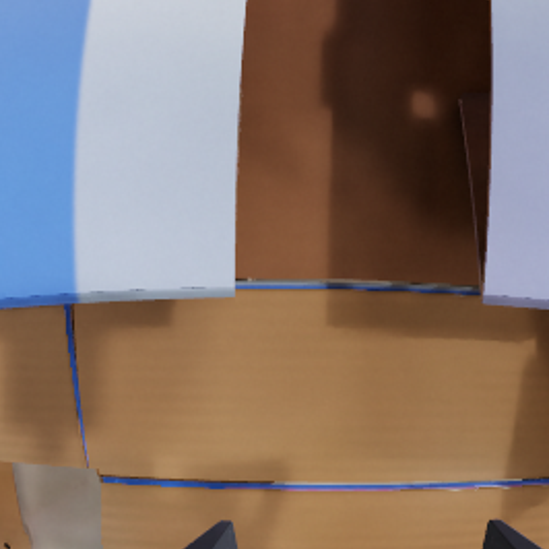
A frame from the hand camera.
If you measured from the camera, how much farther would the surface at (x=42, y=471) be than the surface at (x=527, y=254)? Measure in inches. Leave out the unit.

16.8

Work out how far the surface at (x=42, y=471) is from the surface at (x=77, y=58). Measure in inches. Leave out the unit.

22.4

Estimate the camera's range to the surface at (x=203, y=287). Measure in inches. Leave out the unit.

5.0

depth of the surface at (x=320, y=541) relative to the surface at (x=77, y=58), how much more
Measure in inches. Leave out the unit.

3.3

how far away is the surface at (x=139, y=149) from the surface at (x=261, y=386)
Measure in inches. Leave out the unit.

4.6

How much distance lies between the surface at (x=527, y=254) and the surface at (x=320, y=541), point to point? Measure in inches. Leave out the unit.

6.3

